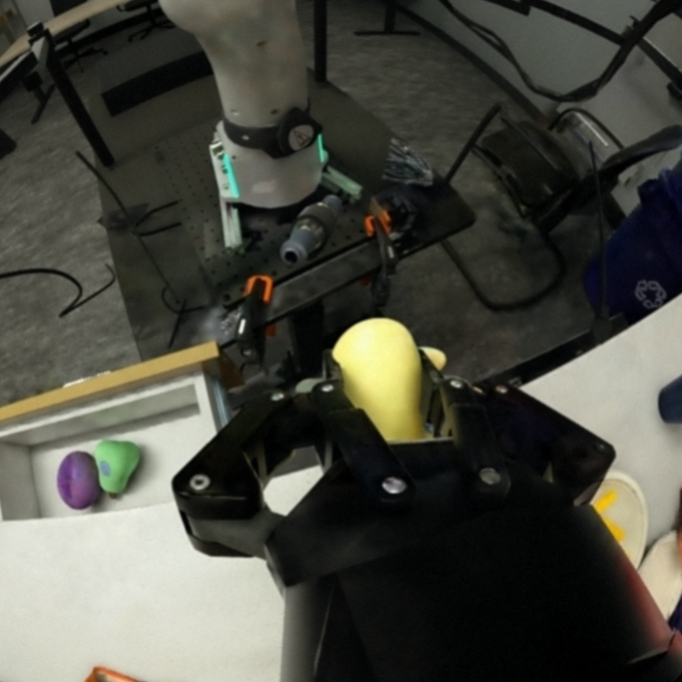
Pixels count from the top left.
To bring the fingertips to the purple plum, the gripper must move thirty-four centimetres left, twenty-six centimetres down and twelve centimetres forward.
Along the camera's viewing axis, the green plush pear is thirty-nine centimetres out.
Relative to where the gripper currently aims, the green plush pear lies twenty-eight centimetres left and twenty-three centimetres down.
